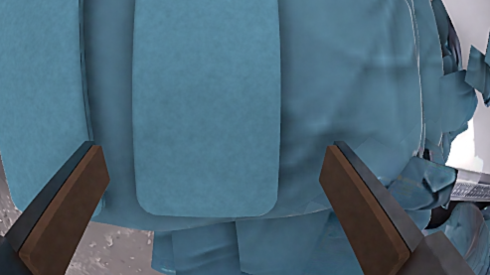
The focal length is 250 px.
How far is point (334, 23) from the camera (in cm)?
10.3
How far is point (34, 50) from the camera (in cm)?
9.3
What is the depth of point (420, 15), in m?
0.143
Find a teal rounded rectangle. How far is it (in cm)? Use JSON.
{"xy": [195, 55], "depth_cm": 9.4}
